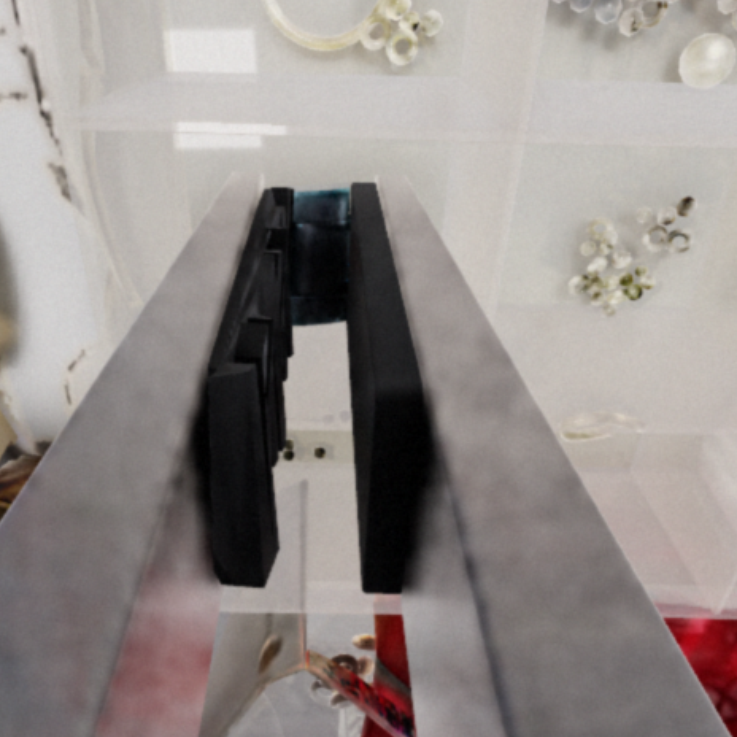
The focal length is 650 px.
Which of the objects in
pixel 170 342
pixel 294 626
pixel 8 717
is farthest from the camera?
pixel 294 626

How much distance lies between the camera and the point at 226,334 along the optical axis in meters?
0.04

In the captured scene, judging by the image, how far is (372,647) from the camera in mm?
124

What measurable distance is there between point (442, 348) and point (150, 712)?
0.089 ft

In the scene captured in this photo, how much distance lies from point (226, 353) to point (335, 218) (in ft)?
0.13

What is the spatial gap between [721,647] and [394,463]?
10.0 cm

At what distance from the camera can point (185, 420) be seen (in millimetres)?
36

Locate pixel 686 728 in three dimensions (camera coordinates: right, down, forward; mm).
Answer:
(11, 12, 22)

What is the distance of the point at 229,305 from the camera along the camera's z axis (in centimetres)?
5.0

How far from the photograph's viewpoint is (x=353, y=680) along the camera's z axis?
3.89 inches

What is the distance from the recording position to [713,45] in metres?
0.09

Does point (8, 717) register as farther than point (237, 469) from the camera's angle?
No

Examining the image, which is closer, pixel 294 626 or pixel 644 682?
pixel 644 682

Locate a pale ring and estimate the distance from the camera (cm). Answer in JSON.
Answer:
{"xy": [399, 3], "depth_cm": 8.7}

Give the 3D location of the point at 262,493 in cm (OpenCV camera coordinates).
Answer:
(-0.8, 0.9, 4.7)

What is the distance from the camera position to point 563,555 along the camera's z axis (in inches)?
1.13

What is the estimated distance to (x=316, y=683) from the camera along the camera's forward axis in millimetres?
130

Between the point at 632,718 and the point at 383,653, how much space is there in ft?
0.31
